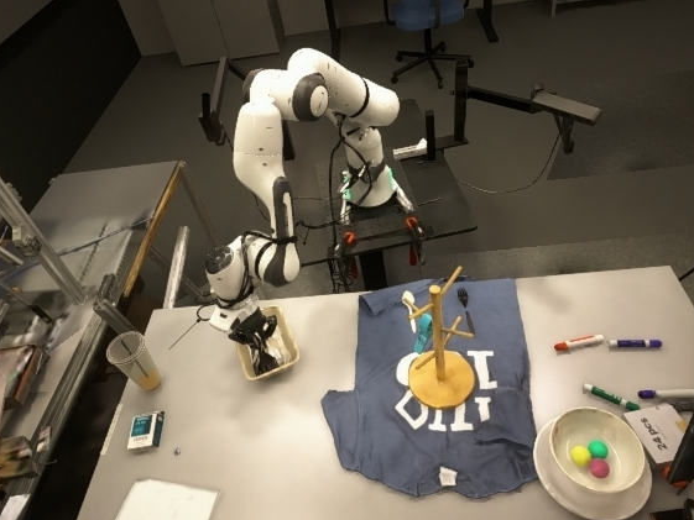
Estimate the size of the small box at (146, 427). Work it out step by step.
True span ≈ 9.4 cm
Edges: (142, 450), (149, 412)
Span in pixels = sqrt((149 - 142)^2 + (450 - 412)^2) = 39 px
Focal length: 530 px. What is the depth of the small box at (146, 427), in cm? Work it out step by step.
Depth = focal length * true span / span in pixels = 530 * 9.4 / 39 = 127.7 cm
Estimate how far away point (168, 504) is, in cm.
119.4
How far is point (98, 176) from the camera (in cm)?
233.0
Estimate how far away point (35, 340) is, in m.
1.632
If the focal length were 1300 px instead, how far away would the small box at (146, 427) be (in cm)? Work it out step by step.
Depth = focal length * true span / span in pixels = 1300 * 9.4 / 39 = 313.3 cm
